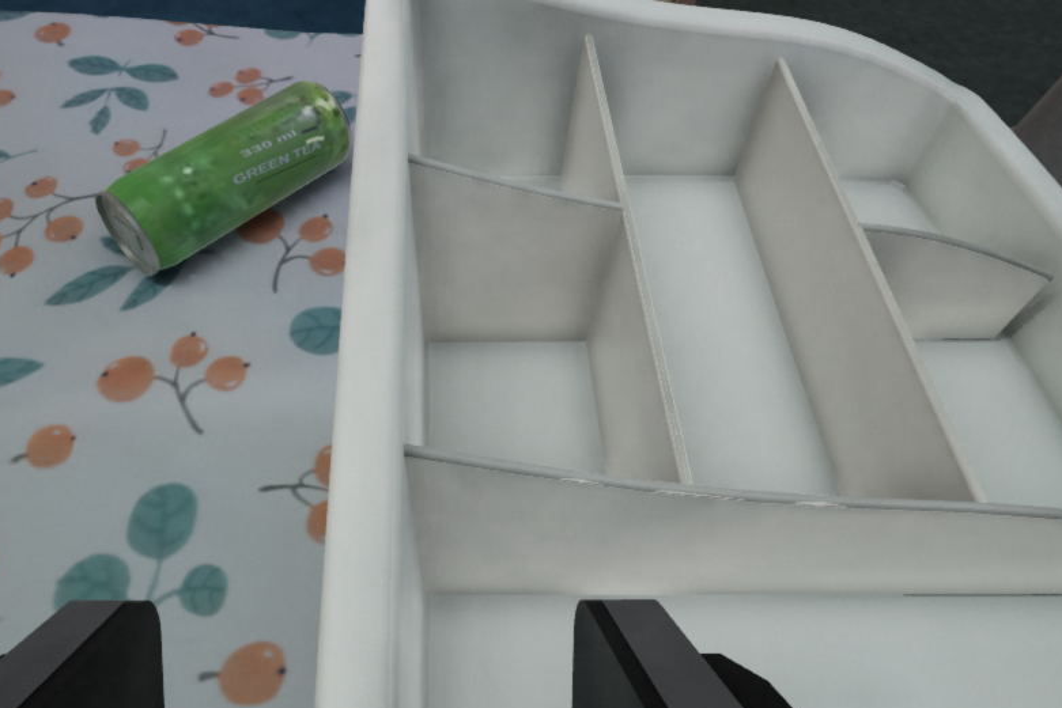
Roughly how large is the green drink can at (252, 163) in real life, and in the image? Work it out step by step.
Physical span ≈ 15.4 cm
Opposite edges: (114, 239), (345, 113)
Apparent span = √((345 − 114)² + (239 − 113)²) = 263 px
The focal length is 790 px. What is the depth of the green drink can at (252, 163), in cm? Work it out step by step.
Distance from the camera = focal length × physical span / apparent span = 790 × 15.4 / 263 = 46.3 cm
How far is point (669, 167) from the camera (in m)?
0.210
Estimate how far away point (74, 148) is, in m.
0.525
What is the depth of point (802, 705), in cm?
13.6
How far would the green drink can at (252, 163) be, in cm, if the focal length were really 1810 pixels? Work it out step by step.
Distance from the camera = focal length × physical span / apparent span = 1810 × 15.4 / 263 = 106.0 cm
